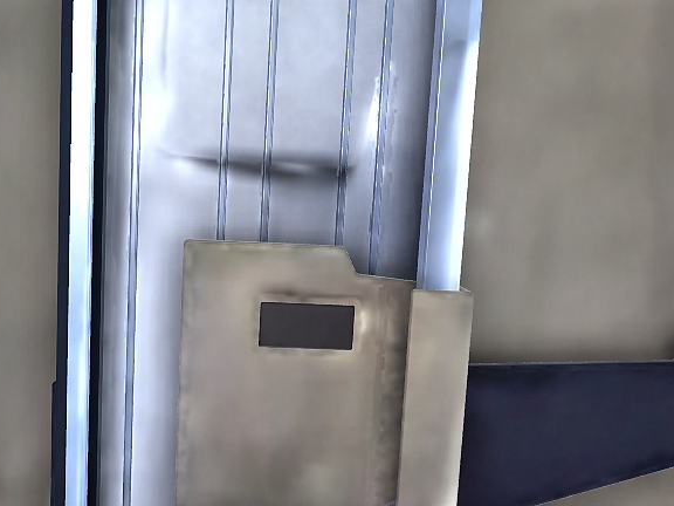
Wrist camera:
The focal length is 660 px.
How far does the camera sit from the point at 81,251, in centimeters? Answer in JSON.
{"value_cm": 9.2}

How far does the camera sit from the point at 47,343, in centimeters? Answer in JSON.
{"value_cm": 11.5}

How far does the camera sit from the point at 201,433, in centimeters? Answer in JSON.
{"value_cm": 10.1}

How far does the camera sit from the point at 446,364, in centimeters? Answer in JSON.
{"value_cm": 9.8}

How far does the camera sit from the point at 211,428, in centimeters? Answer in JSON.
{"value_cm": 10.1}

How far does the camera sit from the point at 522,329, in centimeters? Answer in JSON.
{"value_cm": 13.3}

